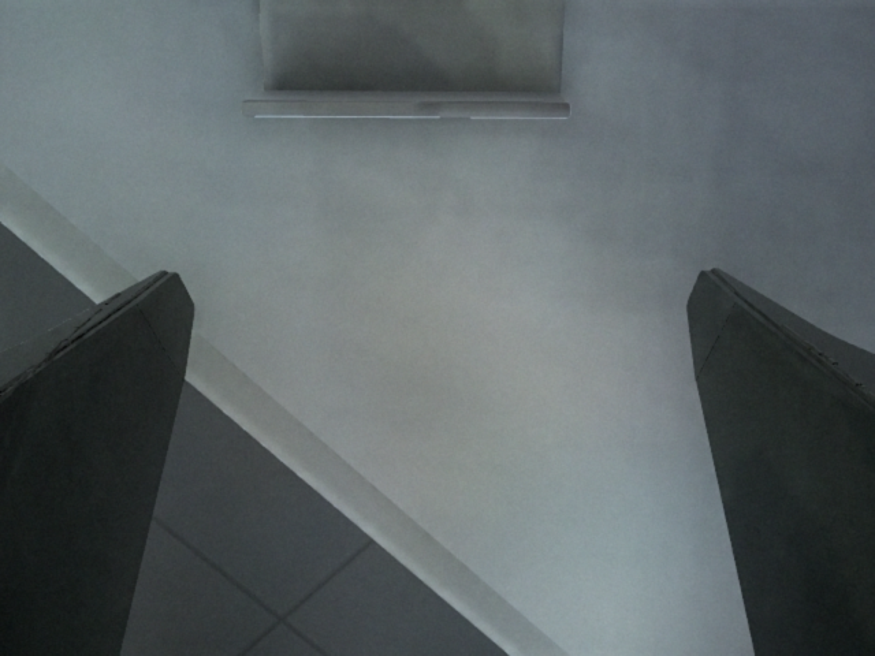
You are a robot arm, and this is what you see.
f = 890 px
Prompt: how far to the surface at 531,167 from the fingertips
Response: 5.2 centimeters

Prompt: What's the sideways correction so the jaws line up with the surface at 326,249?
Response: 2.4 centimeters to the left

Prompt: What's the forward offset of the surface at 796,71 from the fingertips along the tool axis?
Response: 5.4 centimeters

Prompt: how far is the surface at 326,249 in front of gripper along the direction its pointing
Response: 3.1 centimeters

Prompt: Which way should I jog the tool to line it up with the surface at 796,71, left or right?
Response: right

